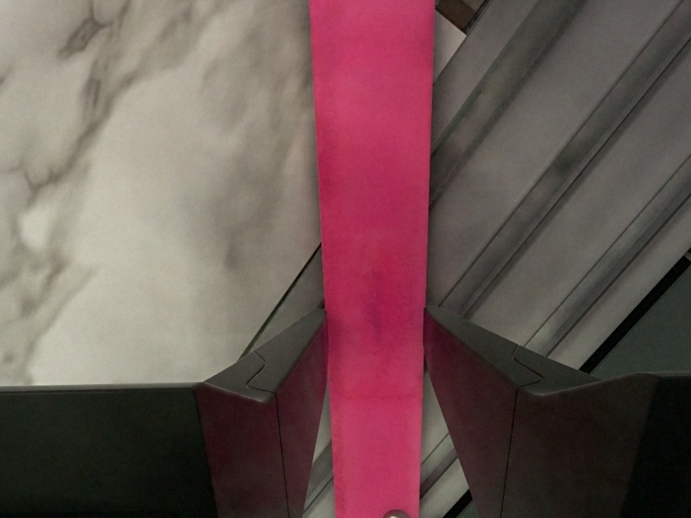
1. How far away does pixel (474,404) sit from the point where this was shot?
Approx. 7.2 cm.
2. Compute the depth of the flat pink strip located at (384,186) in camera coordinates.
Approx. 9.5 cm.
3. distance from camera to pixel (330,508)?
Approx. 13.0 cm.
